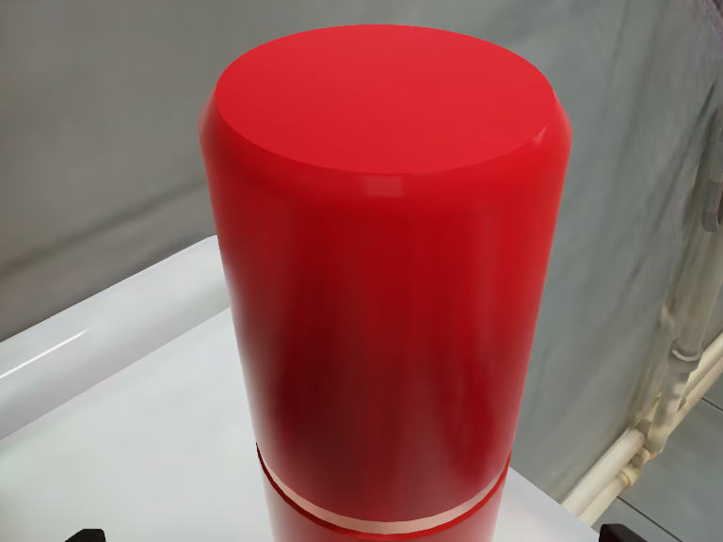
Input: Now find how far the spot at (521, 80) is from the spot at (506, 401). Measure in centimeters. Number only.
Output: 3.4
Input: Measure the straight-line distance from the spot at (379, 422) to the spot at (267, 404). Measure in centimeters. Number only.
Output: 1.4
Input: From this vantage point, how far off is the spot at (527, 343)? Measure in centimeters. Number only.
Output: 7.7
Input: How far is it from the spot at (484, 310) over to the spot at (305, 303)? Measure in centimeters. Number only.
Output: 1.6
Input: Taking 4.5 centimeters as the threshold, is the spot at (305, 303) beyond it from the camera? Write 1 for yes and 0 for no.
Output: 1
Input: Is the spot at (484, 310) more distant from the camera than 3 centimeters? Write 1 for yes and 0 for no.
Output: 1
Input: What's the camera's distance to the spot at (521, 80)? Measure in centimeters. Number only.
Output: 6.9
Input: Tell me the distance from the viewpoint to the spot at (379, 422). Measure in centimeters. Number only.
Output: 7.2
